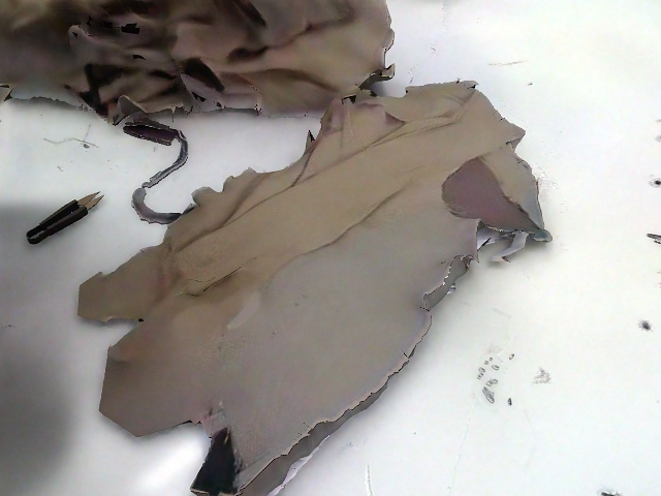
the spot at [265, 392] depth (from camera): 23.2 inches
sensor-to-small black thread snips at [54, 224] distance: 29.6 inches
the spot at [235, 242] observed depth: 28.3 inches
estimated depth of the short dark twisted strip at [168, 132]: 35.0 inches
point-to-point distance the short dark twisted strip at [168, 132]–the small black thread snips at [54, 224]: 8.3 inches
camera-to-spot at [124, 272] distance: 27.9 inches
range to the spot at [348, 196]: 30.1 inches
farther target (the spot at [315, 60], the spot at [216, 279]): the spot at [315, 60]
